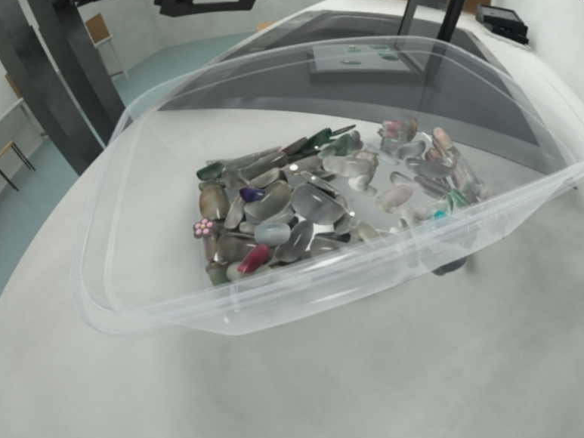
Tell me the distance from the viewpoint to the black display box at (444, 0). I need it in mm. 135
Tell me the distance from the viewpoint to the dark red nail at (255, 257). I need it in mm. 89
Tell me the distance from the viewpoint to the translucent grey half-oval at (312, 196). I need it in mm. 103
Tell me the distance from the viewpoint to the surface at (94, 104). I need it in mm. 377
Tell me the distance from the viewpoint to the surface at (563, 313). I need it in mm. 68
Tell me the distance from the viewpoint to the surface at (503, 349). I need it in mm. 68
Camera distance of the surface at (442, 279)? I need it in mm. 89
